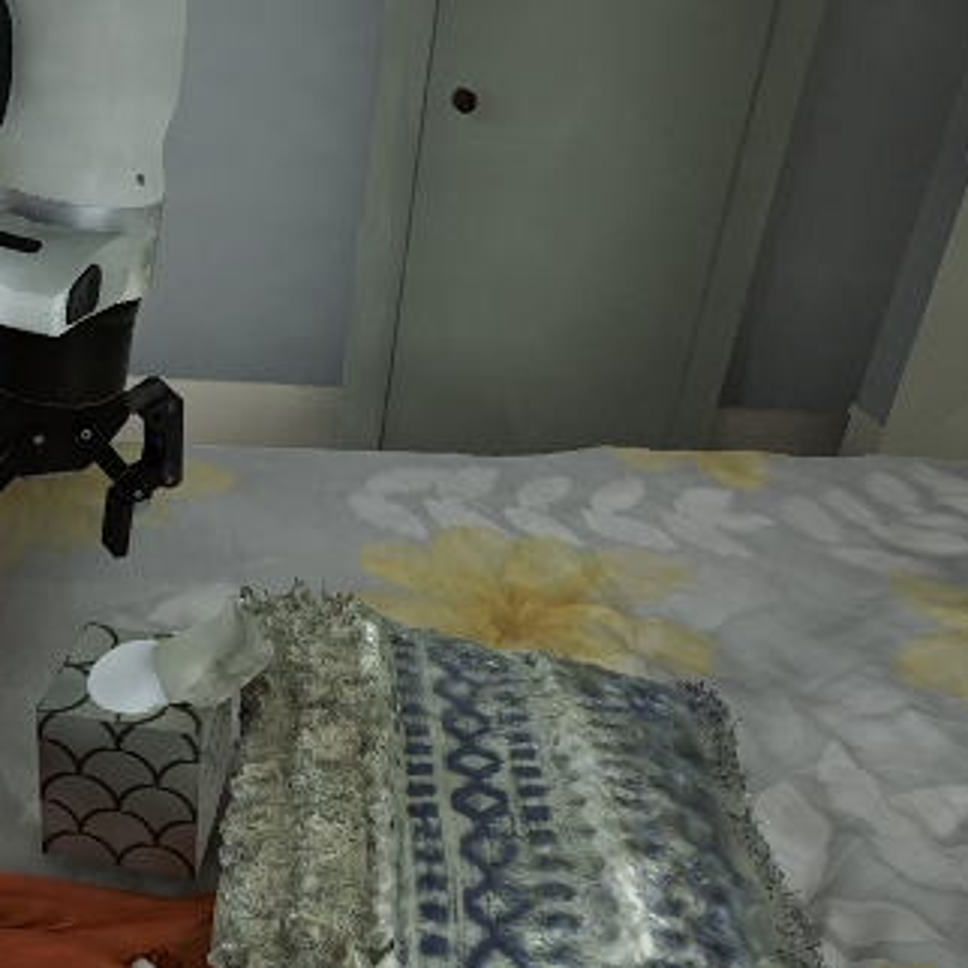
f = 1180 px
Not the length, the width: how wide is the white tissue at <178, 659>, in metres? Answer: 0.081 m.
